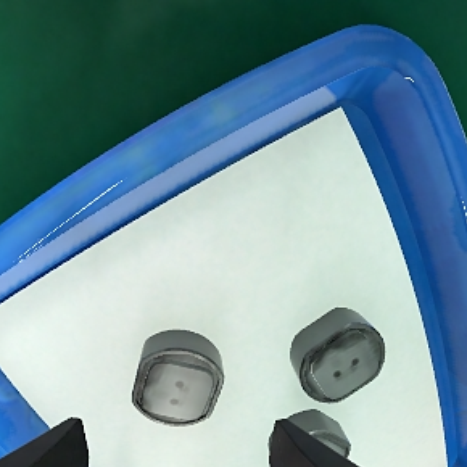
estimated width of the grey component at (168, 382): 2.4 centimeters
